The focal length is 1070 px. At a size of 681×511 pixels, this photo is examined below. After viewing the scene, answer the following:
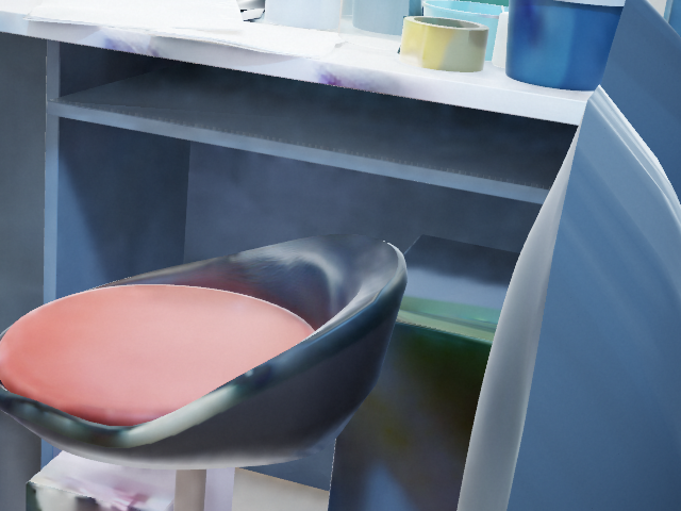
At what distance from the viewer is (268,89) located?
155.8 cm

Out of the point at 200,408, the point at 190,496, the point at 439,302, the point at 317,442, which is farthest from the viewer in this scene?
the point at 439,302

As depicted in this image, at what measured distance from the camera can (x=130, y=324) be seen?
1069 mm

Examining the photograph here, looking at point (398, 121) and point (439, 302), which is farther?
point (398, 121)

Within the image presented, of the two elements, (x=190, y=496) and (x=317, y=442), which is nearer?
(x=317, y=442)

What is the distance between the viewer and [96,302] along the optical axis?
3.661 feet

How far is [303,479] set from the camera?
1.909 metres

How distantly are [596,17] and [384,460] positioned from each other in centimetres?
53.7

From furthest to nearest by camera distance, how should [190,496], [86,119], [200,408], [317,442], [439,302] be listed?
[86,119] → [439,302] → [190,496] → [317,442] → [200,408]

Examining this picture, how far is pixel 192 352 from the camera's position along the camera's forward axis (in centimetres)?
101.7

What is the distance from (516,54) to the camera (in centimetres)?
115.2

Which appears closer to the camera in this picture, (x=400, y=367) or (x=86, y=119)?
(x=400, y=367)

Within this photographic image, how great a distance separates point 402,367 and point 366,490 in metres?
0.164

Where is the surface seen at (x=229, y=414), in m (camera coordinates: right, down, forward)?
(-0.093, 0.133, 0.896)

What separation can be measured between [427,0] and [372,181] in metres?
0.432

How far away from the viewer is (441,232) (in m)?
1.699

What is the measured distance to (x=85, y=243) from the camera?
151.0 cm

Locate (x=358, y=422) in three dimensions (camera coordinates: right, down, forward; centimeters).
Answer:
(2.0, 18.9, 122.1)

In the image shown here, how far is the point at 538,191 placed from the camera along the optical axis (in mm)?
1185

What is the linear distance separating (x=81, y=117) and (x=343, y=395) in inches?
23.21

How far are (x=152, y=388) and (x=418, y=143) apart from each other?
53.3cm

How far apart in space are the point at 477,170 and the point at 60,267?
0.593m

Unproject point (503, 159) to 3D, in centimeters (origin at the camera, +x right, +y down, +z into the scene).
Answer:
(19.8, -11.6, 130.0)
